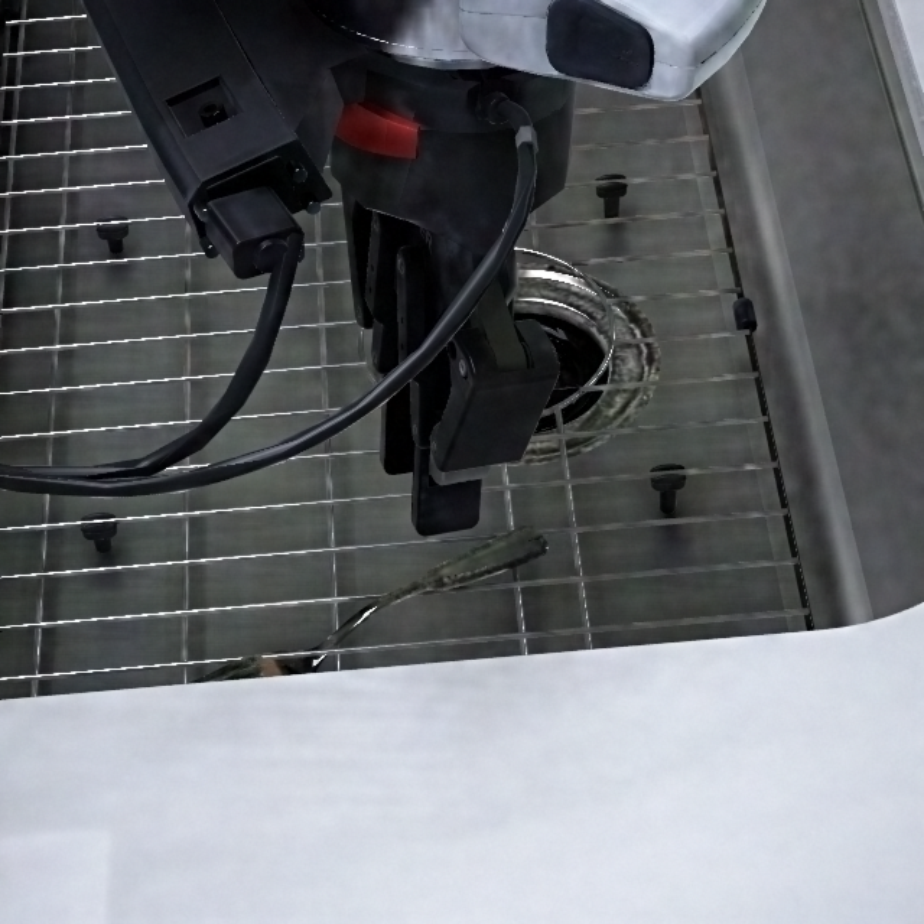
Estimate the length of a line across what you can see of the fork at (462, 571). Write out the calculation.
True span ~ 9.2 cm
Endpoints: (343, 624), (542, 536)
Span in the image = sqrt((542 - 343)**2 + (624 - 536)**2) = 218 px
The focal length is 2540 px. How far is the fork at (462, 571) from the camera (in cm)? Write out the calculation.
Distance = focal length * true span / span in the image = 2540 * 9.2 / 218 = 107.2 cm
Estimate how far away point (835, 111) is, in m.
1.020
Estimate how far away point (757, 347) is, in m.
1.152
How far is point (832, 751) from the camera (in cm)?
69.9
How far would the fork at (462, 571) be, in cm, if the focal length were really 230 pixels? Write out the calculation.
Distance = focal length * true span / span in the image = 230 * 9.2 / 218 = 9.7 cm
